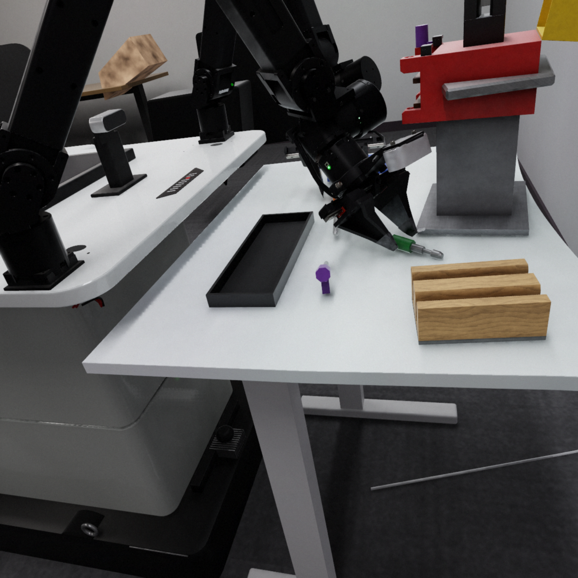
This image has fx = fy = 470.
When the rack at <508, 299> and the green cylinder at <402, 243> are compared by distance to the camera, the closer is the rack.
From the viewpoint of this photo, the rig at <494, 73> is 527 mm away.
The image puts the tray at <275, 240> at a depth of 691 mm.
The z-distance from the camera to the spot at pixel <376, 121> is 615 mm.
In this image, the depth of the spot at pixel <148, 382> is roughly 897 mm.
